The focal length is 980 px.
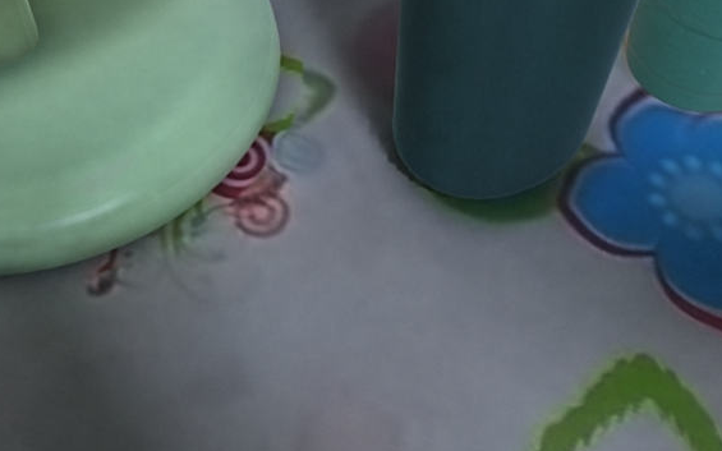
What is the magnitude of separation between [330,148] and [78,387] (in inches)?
4.65

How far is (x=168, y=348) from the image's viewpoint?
29.1cm

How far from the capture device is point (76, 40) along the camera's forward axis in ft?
1.10

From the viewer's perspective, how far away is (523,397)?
0.29 metres

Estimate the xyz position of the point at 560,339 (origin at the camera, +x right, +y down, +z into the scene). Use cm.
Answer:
(6.0, 3.5, 29.8)

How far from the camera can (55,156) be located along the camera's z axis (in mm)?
307

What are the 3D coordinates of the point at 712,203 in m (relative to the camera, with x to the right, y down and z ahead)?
(0.114, -0.006, 0.330)

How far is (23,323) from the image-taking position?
294 millimetres

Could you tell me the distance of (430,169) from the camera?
315 millimetres

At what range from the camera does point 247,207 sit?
32.3cm

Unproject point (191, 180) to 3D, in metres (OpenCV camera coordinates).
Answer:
(-0.055, -0.014, 0.317)

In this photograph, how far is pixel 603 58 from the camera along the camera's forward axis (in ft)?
0.94

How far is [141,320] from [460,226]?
0.350 ft

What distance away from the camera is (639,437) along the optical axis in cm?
28.0
